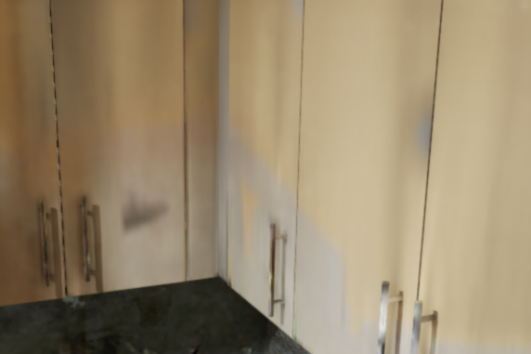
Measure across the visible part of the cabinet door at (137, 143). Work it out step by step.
Real size: about 29.3 cm
Edges: (57, 148), (184, 141)
Size in pixels = sqrt((184 - 57)^2 + (148 - 141)^2) = 127 px
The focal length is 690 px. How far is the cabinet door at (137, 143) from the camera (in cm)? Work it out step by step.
Depth = focal length * real size / size in pixels = 690 * 29.3 / 127 = 159.2 cm
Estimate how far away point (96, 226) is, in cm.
163.3
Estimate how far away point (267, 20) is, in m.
1.418
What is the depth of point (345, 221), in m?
1.222
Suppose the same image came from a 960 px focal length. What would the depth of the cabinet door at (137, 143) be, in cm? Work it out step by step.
Depth = focal length * real size / size in pixels = 960 * 29.3 / 127 = 221.5 cm
